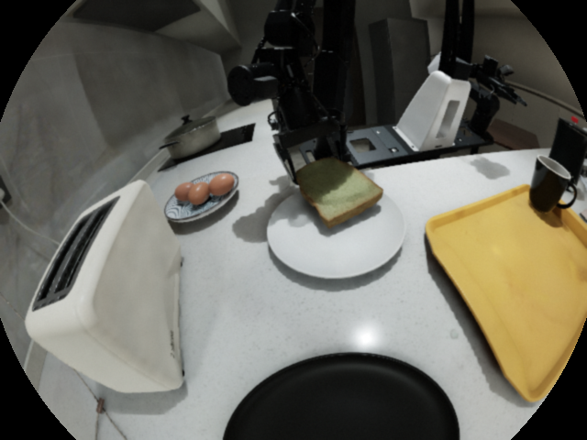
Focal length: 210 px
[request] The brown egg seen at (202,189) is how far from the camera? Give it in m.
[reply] 0.407 meters
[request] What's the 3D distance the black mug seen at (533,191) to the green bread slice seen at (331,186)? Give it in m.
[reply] 0.426 meters
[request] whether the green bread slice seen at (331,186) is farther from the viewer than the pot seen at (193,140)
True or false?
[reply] false
